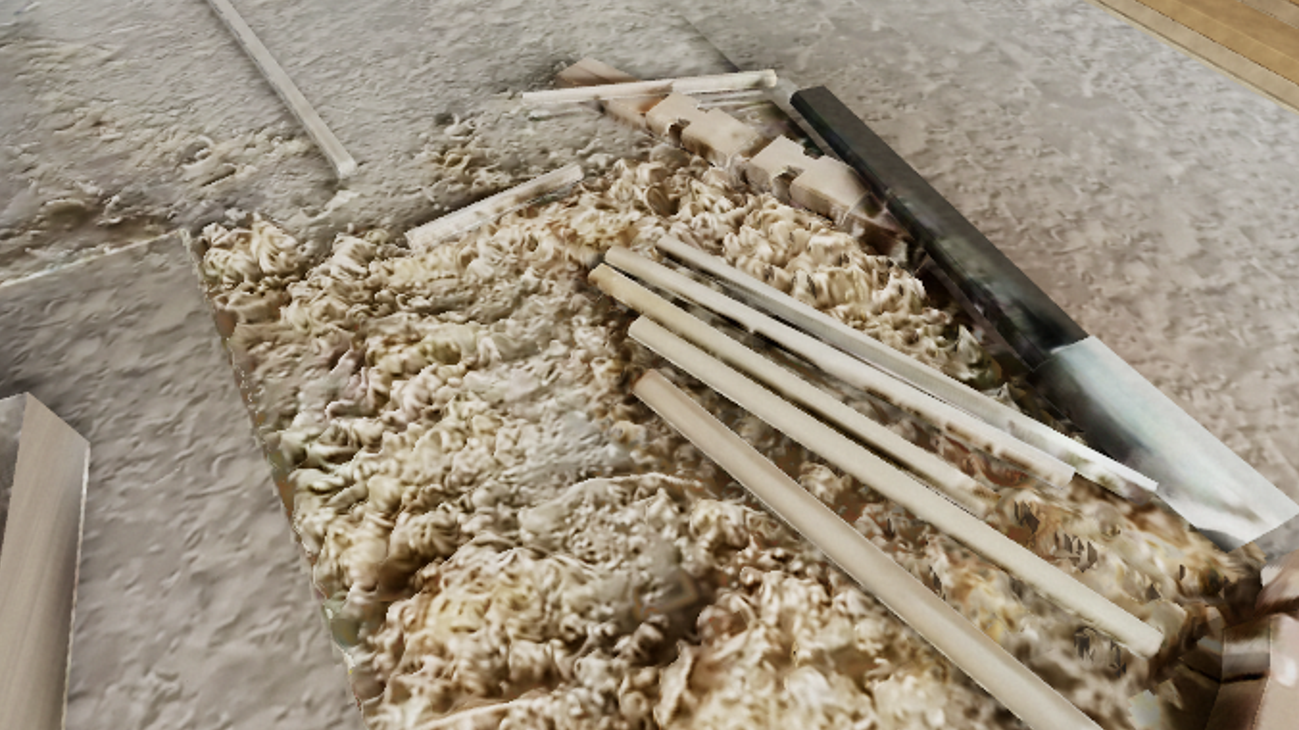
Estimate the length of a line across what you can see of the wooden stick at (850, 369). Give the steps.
Real span ≈ 19.0 cm
Opposite edges: (609, 249), (1070, 480)
Span in pixels = sqrt((1070 - 609)^2 + (480 - 249)^2) = 516 px
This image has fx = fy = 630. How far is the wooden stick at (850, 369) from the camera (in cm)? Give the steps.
Distance from the camera = focal length * real span / span in pixels = 630 * 19.0 / 516 = 23.2 cm
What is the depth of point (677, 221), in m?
0.29
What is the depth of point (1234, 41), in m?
1.06
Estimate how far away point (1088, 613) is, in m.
0.19
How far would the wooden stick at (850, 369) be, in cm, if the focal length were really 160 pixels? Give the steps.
Distance from the camera = focal length * real span / span in pixels = 160 * 19.0 / 516 = 5.9 cm
